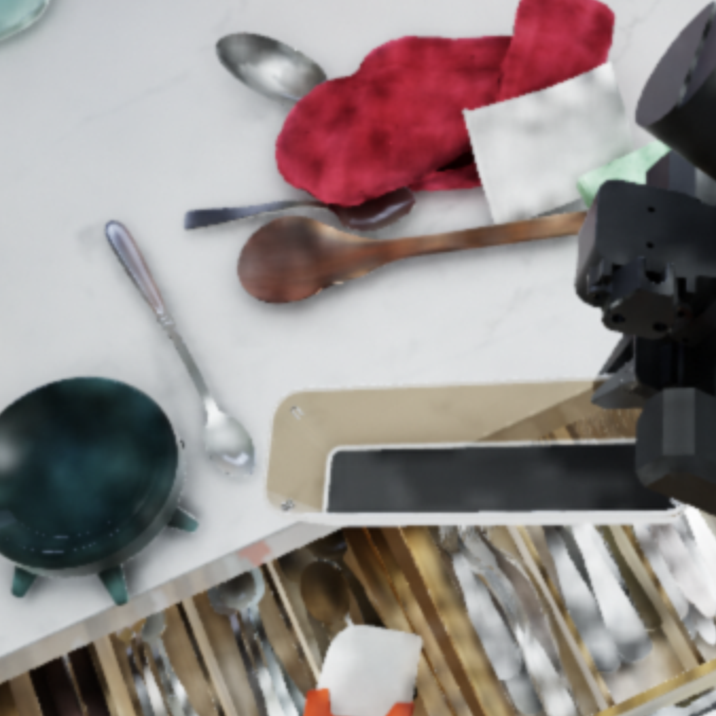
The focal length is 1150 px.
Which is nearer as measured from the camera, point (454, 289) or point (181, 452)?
point (181, 452)

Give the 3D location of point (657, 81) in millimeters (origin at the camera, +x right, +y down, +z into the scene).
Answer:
(117, -108, 451)

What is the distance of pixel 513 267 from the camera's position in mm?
748

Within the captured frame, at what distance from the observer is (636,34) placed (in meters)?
0.829

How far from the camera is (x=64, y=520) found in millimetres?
681

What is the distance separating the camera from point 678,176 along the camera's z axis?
55.6 cm

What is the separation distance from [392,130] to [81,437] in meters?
0.288

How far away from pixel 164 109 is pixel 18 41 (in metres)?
0.150

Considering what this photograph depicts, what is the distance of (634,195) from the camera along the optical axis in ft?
1.630

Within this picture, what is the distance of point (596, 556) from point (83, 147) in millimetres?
479

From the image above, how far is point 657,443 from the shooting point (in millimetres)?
477

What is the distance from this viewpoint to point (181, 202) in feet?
2.689

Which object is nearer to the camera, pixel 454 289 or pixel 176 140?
pixel 454 289

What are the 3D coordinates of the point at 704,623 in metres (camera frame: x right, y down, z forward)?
(0.246, 0.188, 0.792)

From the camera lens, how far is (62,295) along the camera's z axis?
796 millimetres

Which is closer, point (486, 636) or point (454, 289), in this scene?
point (454, 289)

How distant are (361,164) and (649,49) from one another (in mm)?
226
